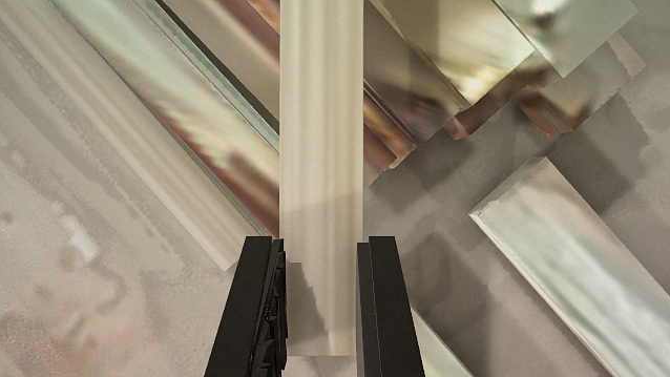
Prompt: Depth of the spot at pixel (x=550, y=120) minus depth of the slat at pixel (x=248, y=170)?
(A) 1.1 inches
(B) 1.9 inches
Response: B

Prompt: How far into the scene is the spot at pixel (x=587, y=312), counting from the camera?
(A) 4.5 inches
(B) 9.2 inches
Response: B

Prompt: Give the 3D distance separating the slat at pixel (x=248, y=170) and the spot at pixel (x=435, y=299).
(A) 9.5 inches
(B) 2.2 inches
(C) 4.6 inches
(D) 1.1 inches
Response: C

Prompt: Compared with the spot at pixel (x=560, y=6), is the spot at pixel (x=435, y=299) farther from the camera?
(A) Yes
(B) No
Response: A

Prompt: From the camera, how far is the spot at pixel (x=82, y=338)?
(A) 17.7 inches
(B) 10.0 inches
Response: B

